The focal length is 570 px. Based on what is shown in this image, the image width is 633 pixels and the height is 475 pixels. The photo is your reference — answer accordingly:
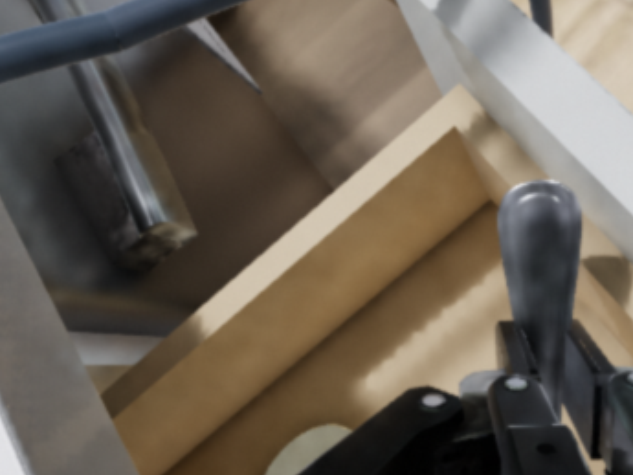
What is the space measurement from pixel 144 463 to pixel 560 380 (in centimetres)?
23.5

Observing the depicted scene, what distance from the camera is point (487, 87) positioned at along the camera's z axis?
17.5cm

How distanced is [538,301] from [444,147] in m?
0.090

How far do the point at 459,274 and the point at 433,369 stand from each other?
52mm

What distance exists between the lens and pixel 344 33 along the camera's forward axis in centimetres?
122.3

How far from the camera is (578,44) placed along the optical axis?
0.288 meters

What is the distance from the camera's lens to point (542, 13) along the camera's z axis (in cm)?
21.6

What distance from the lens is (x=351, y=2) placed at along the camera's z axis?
123.2cm

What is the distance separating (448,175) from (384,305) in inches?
3.80

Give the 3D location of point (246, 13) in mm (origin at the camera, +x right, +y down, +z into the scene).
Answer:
(-146, -512, 1344)

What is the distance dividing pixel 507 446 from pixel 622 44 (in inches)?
10.49

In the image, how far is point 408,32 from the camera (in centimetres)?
115.8

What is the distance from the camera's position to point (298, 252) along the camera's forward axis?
22.3cm

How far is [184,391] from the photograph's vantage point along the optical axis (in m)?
0.263

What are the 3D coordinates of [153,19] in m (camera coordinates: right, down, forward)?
(-0.033, -0.046, 0.129)

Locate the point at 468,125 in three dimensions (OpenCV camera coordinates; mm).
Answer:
(57, -42, 204)

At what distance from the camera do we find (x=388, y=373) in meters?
0.300

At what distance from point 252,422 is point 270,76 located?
3.470 feet
